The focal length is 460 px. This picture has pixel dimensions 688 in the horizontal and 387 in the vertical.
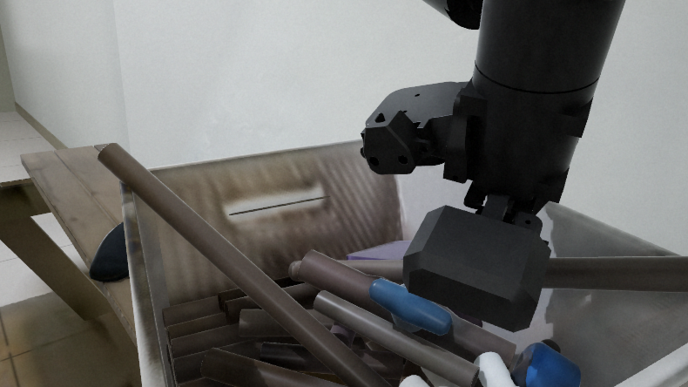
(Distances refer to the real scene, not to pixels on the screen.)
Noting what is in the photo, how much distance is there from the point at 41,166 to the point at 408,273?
105.8 centimetres

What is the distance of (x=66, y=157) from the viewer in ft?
3.52

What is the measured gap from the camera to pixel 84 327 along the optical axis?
1.17 m

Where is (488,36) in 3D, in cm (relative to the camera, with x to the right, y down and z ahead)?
(6.4, -7.0, 20.4)

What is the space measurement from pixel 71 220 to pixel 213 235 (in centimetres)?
55.4

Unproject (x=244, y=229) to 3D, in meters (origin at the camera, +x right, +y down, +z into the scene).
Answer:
(-0.101, 0.037, 0.461)

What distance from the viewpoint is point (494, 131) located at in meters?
0.22

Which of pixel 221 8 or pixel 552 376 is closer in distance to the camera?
pixel 552 376

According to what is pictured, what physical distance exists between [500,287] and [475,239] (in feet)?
0.09

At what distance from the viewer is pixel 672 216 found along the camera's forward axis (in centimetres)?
44.8

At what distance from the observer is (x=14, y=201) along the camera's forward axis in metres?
0.98

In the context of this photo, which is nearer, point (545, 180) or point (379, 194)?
point (545, 180)

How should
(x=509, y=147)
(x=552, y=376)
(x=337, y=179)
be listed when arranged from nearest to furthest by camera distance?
(x=509, y=147), (x=552, y=376), (x=337, y=179)

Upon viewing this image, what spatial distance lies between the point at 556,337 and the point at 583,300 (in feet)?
0.14

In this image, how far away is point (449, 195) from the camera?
0.44 meters

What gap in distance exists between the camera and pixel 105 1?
146.7cm

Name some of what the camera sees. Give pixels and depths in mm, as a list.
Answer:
- long brown pipe (617,271): 270 mm
- brown pipe offcut (271,386): 333 mm

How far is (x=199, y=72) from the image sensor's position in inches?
43.22
